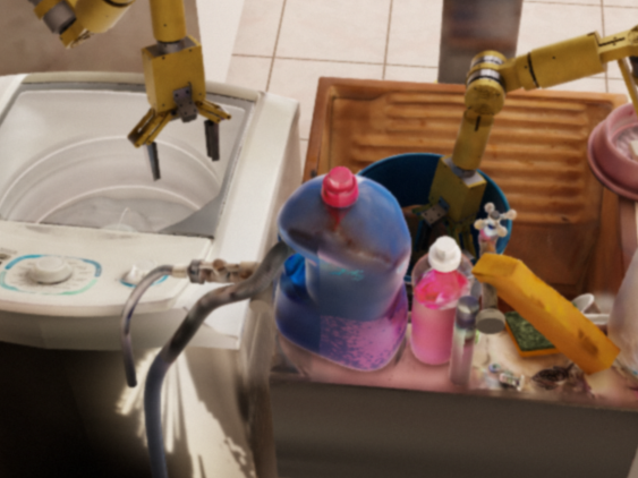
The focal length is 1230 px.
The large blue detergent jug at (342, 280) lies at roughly 1.7 m from the camera.
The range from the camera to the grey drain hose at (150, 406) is 2.0 m.
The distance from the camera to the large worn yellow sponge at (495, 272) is 1.7 m.
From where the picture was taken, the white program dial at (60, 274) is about 1.8 m away.
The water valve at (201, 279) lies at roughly 1.7 m from the camera.
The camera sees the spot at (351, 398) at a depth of 1.8 m.
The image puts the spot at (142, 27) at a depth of 3.2 m.
